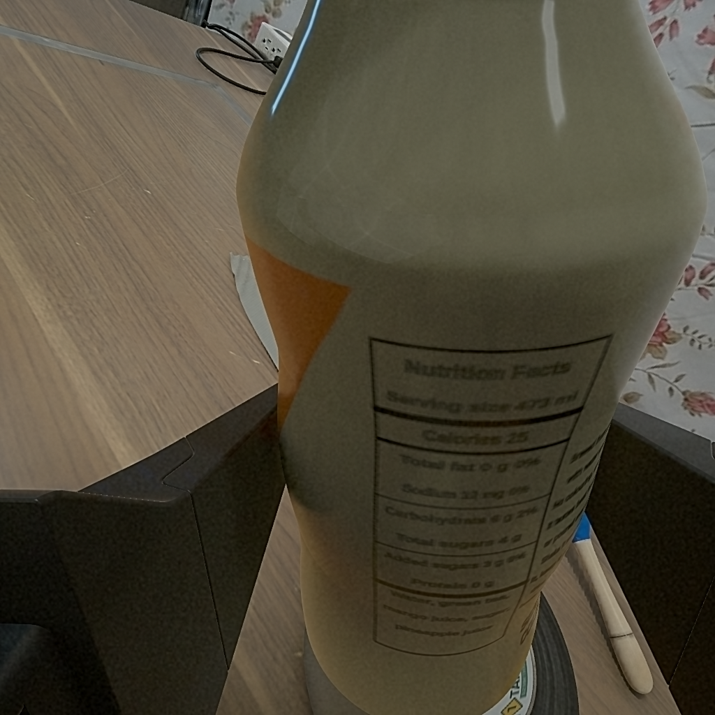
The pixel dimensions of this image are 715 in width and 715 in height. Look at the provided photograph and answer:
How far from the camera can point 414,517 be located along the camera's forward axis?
67mm

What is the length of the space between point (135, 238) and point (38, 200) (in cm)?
6.6

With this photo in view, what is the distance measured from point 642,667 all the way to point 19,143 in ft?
1.949

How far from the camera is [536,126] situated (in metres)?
0.041

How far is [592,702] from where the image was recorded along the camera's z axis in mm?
295

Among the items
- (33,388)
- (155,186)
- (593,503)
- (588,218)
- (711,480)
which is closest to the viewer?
(588,218)

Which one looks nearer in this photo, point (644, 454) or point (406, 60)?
point (406, 60)

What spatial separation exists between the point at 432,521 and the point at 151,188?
43.2cm

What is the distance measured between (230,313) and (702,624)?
336mm

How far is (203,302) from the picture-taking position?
35.0cm

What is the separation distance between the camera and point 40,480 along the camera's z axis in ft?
0.712

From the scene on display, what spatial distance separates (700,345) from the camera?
0.610 metres

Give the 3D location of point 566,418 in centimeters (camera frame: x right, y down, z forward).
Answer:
(2.6, 0.8, 5.7)

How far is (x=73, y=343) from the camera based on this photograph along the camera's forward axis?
27.2cm

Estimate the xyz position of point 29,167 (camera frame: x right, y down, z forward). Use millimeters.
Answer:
(-248, -144, 349)

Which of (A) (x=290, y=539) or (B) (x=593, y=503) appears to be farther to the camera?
(A) (x=290, y=539)

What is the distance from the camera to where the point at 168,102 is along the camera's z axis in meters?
0.536
